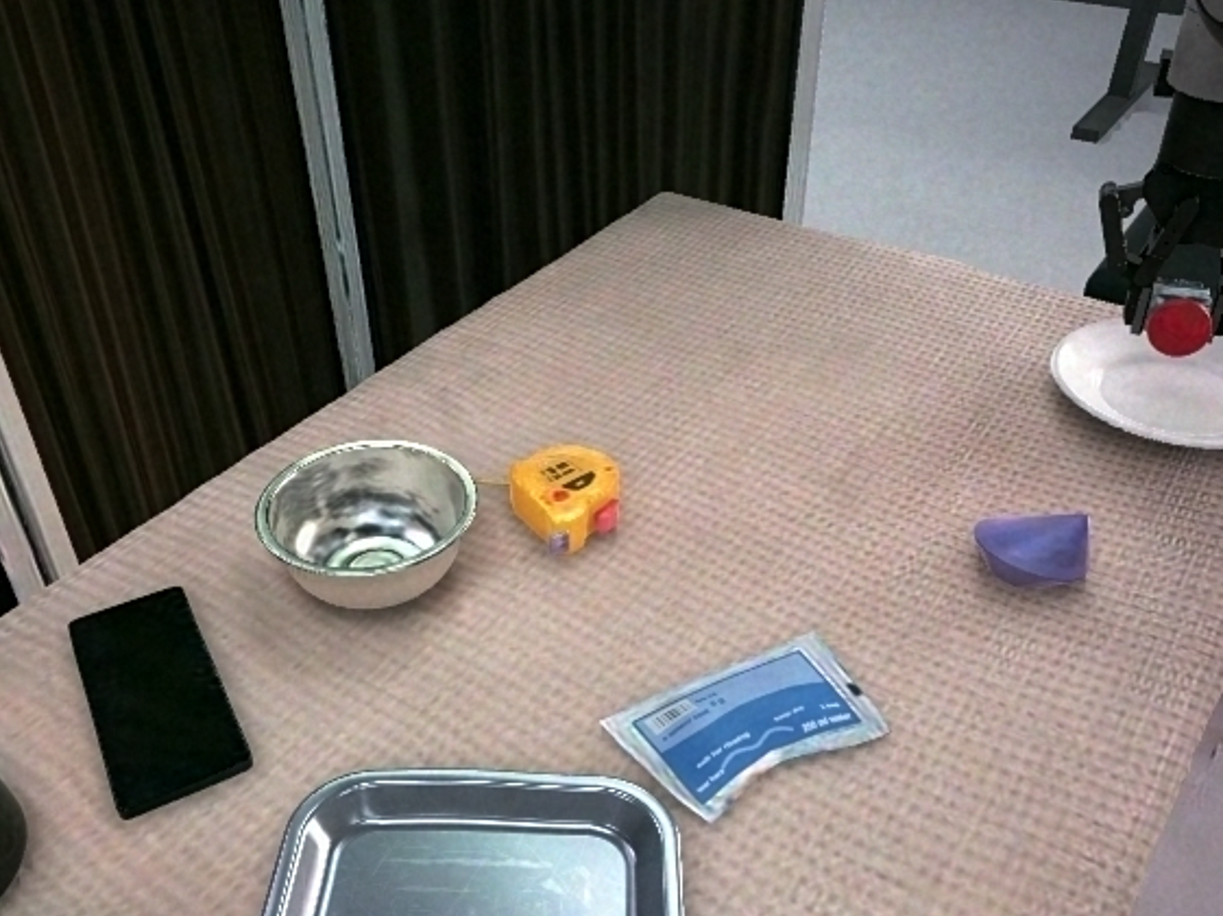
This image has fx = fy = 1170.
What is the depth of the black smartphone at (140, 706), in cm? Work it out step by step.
Actual size ≈ 7.0 cm
Opposite edges: (93, 722), (219, 680)
Size in the image = √((219 - 93)² + (722 - 680)²) = 133 px
Depth = focal length · actual size / size in the image = 1170 · 7.0 / 133 = 61.6 cm
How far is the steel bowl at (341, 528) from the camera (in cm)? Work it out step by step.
Actual size ≈ 12.9 cm
Opposite edges: (255, 523), (470, 523)
Size in the image = 470 - 255 = 215 px
Depth = focal length · actual size / size in the image = 1170 · 12.9 / 215 = 70.2 cm
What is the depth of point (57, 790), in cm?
61.6
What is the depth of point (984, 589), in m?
0.714
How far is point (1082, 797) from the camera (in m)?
0.591
